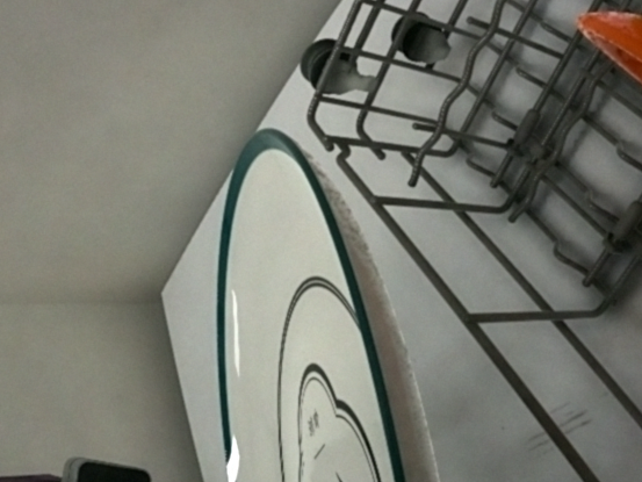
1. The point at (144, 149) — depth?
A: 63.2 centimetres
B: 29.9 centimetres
A
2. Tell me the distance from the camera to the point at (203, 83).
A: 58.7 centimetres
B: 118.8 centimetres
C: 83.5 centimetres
A
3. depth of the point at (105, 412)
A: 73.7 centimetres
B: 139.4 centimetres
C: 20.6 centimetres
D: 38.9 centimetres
A
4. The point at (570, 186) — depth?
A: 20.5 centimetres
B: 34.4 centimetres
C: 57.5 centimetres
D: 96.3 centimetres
B
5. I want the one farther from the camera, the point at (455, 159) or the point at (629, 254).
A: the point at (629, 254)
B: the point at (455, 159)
B
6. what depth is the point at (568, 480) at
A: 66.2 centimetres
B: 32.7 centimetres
B
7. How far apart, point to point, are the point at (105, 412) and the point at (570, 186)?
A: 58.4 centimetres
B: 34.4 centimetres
A
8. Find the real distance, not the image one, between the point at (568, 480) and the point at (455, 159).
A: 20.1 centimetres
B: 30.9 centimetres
A
